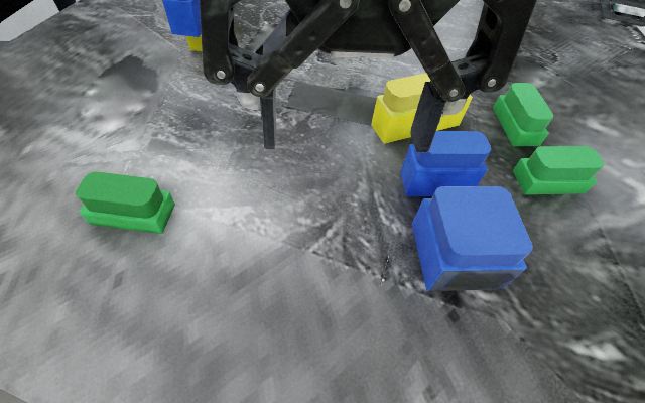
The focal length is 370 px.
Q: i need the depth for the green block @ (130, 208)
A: It's about 281 mm away.
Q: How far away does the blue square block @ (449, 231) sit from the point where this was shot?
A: Depth: 256 mm.
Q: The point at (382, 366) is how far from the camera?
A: Approximately 255 mm.
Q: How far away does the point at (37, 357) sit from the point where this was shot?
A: Somewhere near 246 mm.
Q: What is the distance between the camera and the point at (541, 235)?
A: 326 mm, roughly.
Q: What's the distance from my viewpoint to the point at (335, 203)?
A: The camera is 335 mm from the point at (335, 203).
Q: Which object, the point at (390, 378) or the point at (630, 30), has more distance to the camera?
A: The point at (630, 30), by depth.
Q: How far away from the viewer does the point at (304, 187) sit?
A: Depth: 343 mm.
